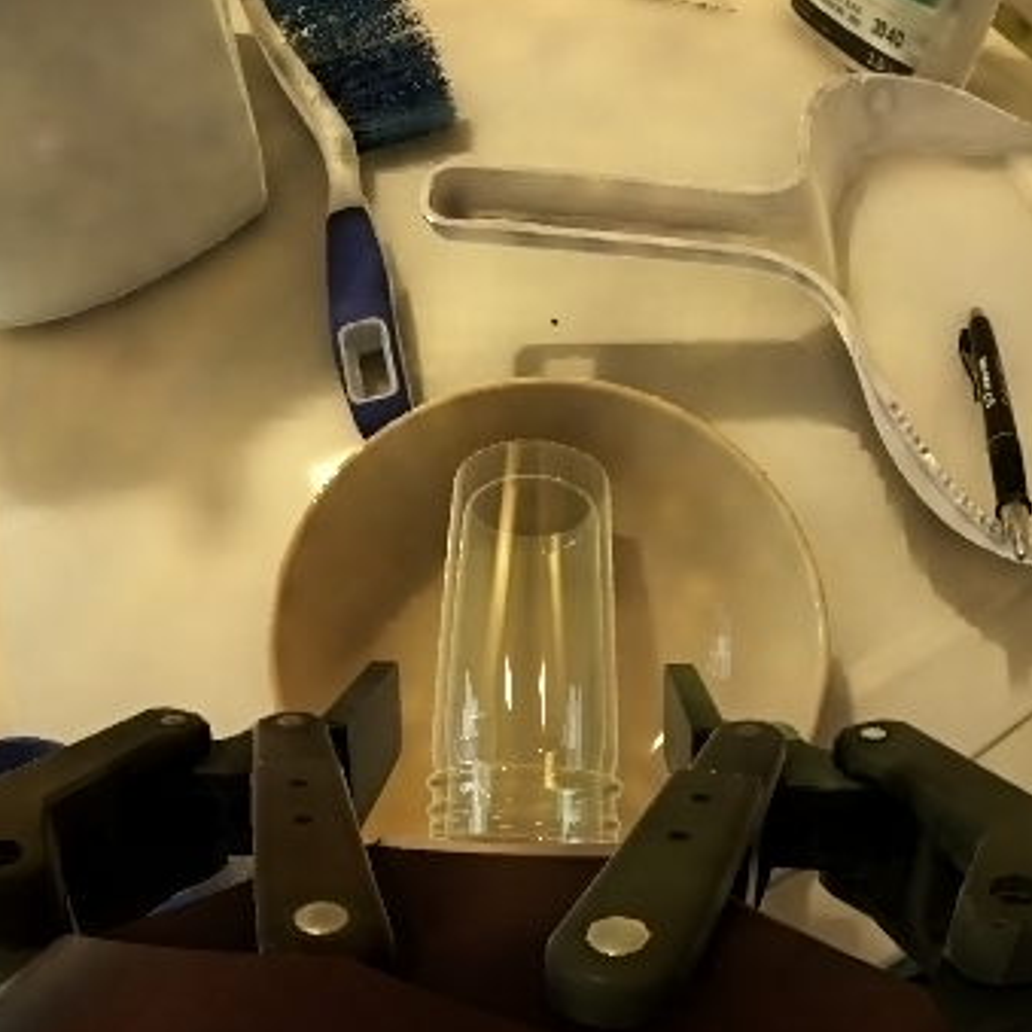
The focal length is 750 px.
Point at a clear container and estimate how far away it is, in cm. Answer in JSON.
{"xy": [543, 753], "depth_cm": 14.7}
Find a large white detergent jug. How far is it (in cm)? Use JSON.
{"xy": [13, 123], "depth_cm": 18.9}
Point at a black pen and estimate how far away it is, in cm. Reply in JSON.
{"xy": [996, 442], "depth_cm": 20.5}
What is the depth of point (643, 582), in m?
0.225
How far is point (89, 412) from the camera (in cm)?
25.9
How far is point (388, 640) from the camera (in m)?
0.209
